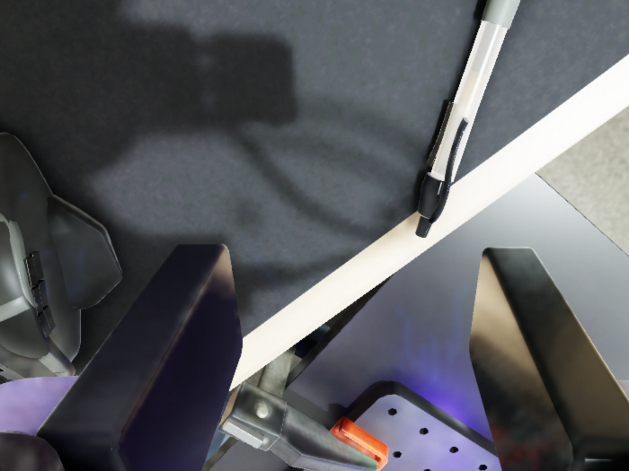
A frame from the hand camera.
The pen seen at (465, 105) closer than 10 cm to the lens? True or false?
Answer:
False.
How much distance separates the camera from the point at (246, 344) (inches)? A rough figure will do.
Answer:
10
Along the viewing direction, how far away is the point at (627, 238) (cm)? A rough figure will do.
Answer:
97
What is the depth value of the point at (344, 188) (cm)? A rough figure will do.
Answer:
21
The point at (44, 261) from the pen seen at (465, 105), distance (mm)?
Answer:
186
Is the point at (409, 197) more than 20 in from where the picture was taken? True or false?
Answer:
False.
